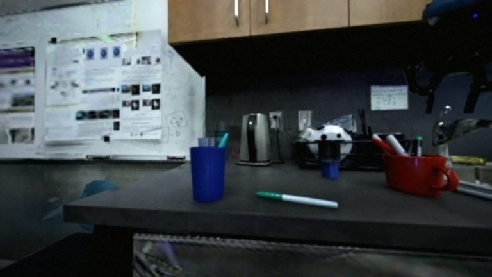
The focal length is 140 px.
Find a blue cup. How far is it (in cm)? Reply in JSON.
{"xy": [213, 163], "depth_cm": 26.7}
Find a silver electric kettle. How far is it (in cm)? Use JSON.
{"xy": [259, 140], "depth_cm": 64.2}
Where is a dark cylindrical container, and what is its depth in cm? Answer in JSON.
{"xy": [329, 155], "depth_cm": 41.6}
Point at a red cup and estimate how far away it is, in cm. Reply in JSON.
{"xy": [421, 179], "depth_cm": 28.5}
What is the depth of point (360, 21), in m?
0.492
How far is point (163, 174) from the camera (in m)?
0.502
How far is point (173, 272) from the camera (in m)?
0.269
